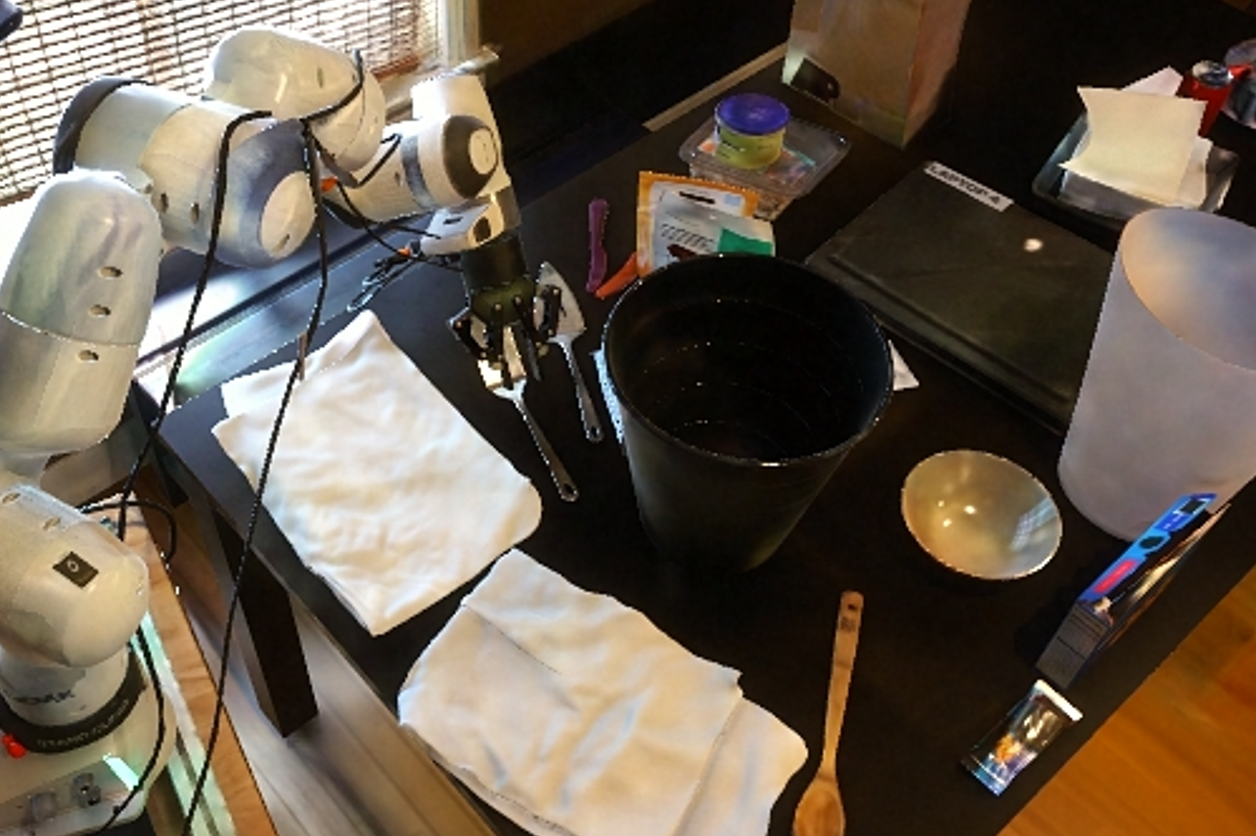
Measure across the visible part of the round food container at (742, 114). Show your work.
Physical size ≈ 9.8 cm
Edge pixels: (714, 114), (789, 114)
Apparent size = 789 − 714 = 75 px
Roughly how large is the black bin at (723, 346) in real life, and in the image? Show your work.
Physical size ≈ 29.7 cm
Edge pixels: (636, 500), (820, 272)
Apparent size = √((820 − 636)² + (500 − 272)²) = 293 px
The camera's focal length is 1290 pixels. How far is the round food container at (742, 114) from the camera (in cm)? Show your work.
Depth = focal length × physical size ÷ apparent size = 1290 × 9.8 ÷ 75 = 168.6 cm
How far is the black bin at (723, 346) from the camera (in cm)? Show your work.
Depth = focal length × physical size ÷ apparent size = 1290 × 29.7 ÷ 293 = 130.8 cm
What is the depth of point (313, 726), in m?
2.096
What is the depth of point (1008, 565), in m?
1.375
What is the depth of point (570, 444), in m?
1.507
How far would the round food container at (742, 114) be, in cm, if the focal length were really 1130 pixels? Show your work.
Depth = focal length × physical size ÷ apparent size = 1130 × 9.8 ÷ 75 = 147.7 cm
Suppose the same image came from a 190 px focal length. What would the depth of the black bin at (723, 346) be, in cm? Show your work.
Depth = focal length × physical size ÷ apparent size = 190 × 29.7 ÷ 293 = 19.3 cm
